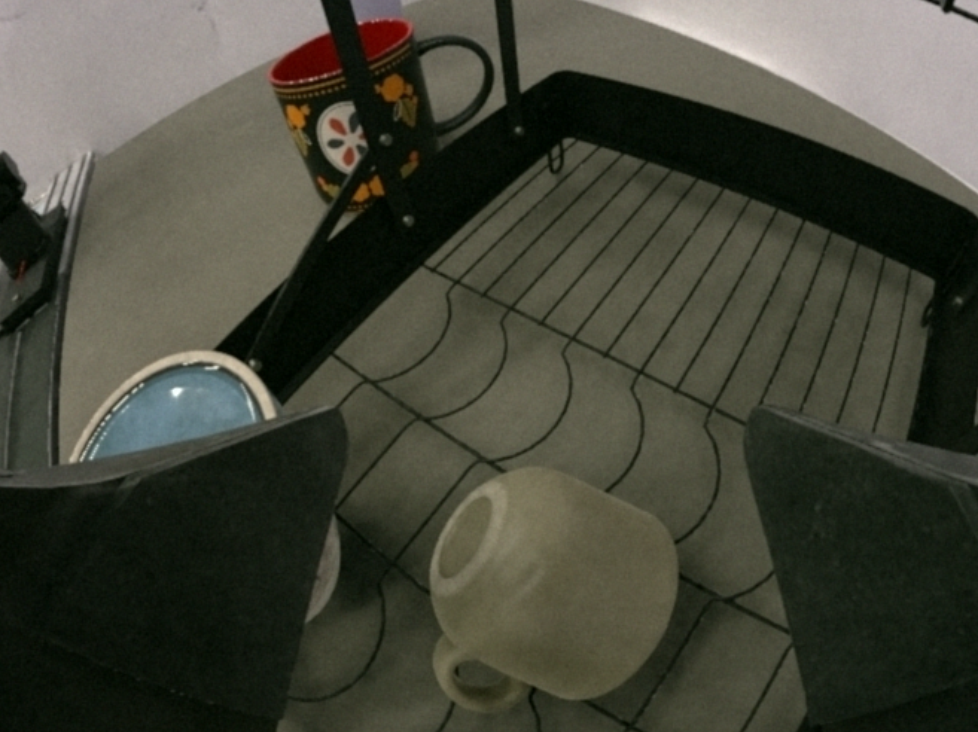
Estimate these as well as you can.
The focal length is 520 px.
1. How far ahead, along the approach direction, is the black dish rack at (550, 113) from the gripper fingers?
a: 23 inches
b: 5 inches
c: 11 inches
c
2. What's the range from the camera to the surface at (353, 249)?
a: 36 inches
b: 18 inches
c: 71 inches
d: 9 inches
d
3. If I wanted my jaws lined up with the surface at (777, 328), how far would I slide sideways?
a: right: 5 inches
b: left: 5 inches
a
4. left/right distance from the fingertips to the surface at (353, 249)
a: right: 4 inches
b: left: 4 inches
b
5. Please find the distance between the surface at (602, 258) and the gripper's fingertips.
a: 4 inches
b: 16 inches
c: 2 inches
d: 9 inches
d
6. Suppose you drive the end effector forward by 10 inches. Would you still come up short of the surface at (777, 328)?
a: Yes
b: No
b
